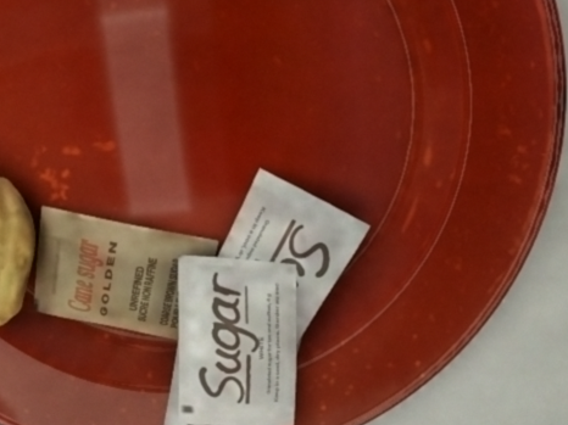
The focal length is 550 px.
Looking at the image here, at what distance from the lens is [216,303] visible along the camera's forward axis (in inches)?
7.15

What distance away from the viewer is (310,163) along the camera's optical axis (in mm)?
180

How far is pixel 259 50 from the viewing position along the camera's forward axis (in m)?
0.17

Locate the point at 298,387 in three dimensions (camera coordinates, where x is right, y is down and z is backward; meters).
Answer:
(0.006, 0.064, -0.194)

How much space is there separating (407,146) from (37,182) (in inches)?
4.91

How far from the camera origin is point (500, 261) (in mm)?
182

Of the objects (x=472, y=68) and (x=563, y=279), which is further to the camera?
(x=563, y=279)

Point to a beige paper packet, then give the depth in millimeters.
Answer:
(107,252), 179 millimeters

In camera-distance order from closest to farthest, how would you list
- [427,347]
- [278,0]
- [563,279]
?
1. [278,0]
2. [427,347]
3. [563,279]

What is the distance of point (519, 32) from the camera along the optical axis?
157 mm

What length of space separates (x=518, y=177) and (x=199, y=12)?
4.55 inches

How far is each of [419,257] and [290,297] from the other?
0.150 ft

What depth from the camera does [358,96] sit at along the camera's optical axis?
17.5cm

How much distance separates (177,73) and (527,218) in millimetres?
125

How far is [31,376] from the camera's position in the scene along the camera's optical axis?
0.592ft

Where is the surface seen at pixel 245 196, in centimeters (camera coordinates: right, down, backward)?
(-1.3, -0.5, -18.1)

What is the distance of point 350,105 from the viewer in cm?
17.5

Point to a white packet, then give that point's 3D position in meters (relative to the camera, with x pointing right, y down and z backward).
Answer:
(246, 356), at (-0.012, 0.049, -0.183)

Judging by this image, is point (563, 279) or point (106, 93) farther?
point (563, 279)
